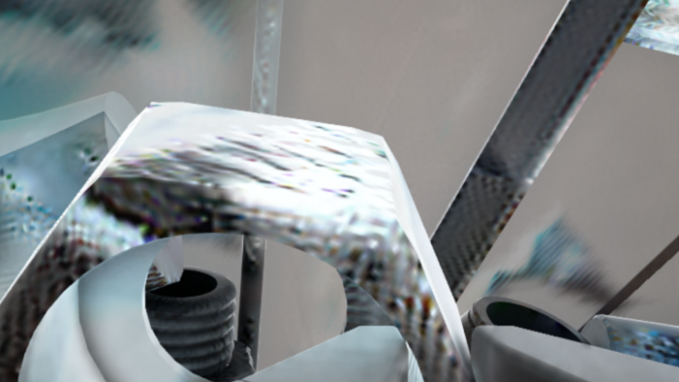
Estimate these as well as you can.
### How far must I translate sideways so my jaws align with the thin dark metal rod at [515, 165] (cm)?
Right 1.7cm

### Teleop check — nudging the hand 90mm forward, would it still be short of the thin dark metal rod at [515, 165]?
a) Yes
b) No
b) No

